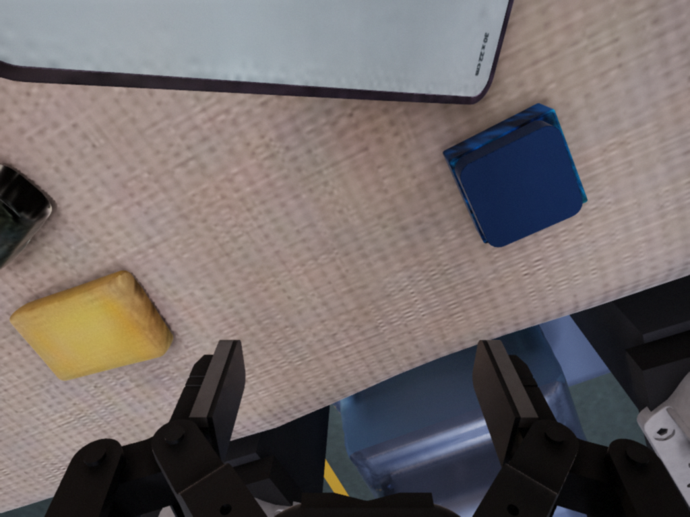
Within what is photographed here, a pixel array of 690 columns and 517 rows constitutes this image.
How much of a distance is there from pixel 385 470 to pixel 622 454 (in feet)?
1.42

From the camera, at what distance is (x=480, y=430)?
0.47 m

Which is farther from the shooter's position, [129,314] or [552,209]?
[129,314]

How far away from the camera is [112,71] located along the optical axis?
0.433ft

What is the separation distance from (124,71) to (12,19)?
1.10 inches

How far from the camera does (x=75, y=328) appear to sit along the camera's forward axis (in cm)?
33.8

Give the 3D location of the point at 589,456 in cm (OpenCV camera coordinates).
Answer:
(6.5, 5.3, 11.8)

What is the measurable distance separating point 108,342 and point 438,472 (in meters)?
0.35

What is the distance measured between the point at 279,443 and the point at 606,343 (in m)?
0.37

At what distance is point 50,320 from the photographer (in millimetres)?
335

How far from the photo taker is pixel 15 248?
306mm

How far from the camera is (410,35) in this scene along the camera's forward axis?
192 millimetres

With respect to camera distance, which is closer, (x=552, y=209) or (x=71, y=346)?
(x=552, y=209)

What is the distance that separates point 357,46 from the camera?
0.18 meters

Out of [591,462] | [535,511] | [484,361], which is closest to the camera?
[535,511]

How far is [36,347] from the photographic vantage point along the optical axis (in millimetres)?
349

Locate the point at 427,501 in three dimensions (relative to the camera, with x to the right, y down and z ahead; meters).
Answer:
(0.019, 0.057, 0.104)

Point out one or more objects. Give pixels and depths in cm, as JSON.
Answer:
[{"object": "blue box", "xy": [503, 163], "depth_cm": 25.1}, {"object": "yellow sponge", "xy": [77, 343], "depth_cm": 34.4}]
